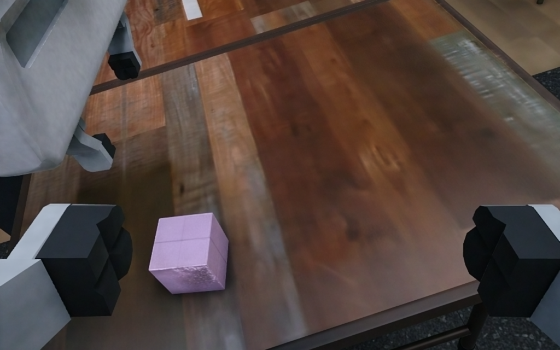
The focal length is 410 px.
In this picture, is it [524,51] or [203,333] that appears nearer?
[203,333]

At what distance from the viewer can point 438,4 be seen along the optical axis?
0.57m

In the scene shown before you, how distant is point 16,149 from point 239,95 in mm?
369

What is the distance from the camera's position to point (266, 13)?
638 mm

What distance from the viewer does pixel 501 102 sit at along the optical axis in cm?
43.5

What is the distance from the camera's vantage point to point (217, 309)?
0.35 metres

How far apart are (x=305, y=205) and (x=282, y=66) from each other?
0.749 ft

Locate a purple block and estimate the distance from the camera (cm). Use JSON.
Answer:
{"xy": [204, 255], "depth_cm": 32.7}

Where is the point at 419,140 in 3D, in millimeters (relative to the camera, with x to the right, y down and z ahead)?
(145, -35, 423)

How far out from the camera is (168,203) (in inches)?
17.09

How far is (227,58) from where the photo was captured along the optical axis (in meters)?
0.58

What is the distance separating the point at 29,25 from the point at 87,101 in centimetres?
42.8

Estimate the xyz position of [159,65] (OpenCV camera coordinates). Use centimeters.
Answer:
(-17.8, -16.2, 60.3)

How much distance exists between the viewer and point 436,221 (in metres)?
0.36

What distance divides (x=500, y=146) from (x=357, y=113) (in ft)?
0.49

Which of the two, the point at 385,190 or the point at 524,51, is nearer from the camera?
the point at 385,190

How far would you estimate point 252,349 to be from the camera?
0.32 metres

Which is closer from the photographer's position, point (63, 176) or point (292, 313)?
point (292, 313)
